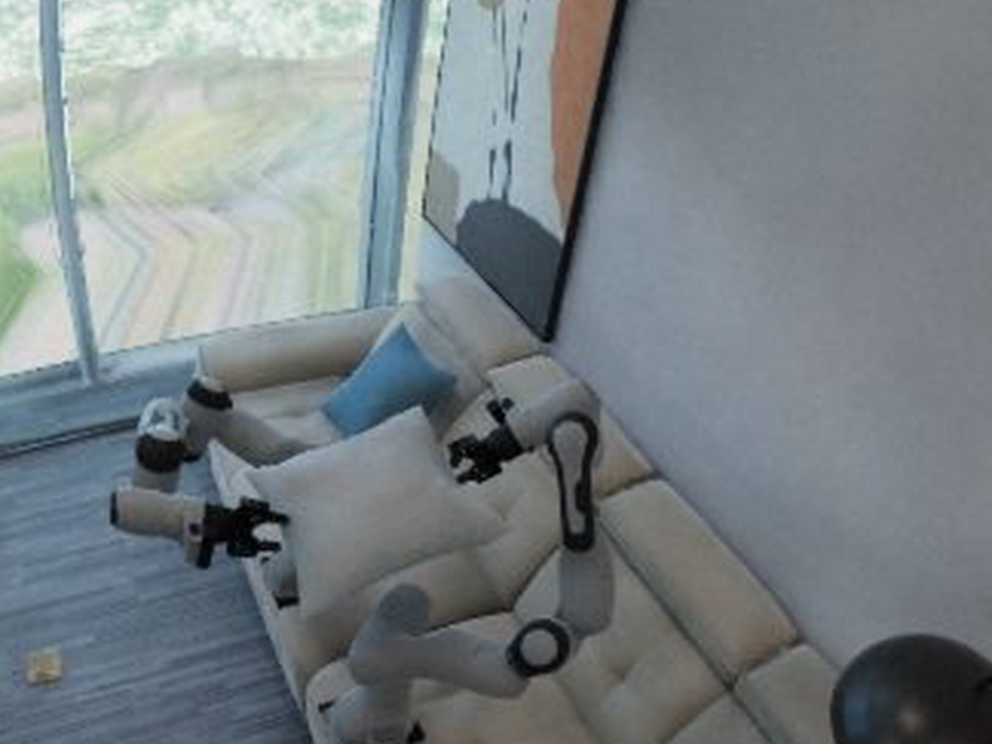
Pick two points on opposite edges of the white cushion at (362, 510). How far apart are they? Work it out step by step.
Actual span ≈ 36.6 cm
Edge pixels: (285, 541), (455, 474)
Span in pixels = √((455 - 285)² + (541 - 474)²) = 183 px
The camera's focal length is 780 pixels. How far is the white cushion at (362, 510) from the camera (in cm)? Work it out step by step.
Distance from the camera = focal length · actual span / span in pixels = 780 · 36.6 / 183 = 156.0 cm
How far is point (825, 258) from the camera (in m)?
1.46
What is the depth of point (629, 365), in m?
2.14
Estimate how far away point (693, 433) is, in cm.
196.3
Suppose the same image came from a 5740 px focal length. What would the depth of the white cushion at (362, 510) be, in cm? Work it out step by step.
Distance from the camera = focal length · actual span / span in pixels = 5740 · 36.6 / 183 = 1148.0 cm
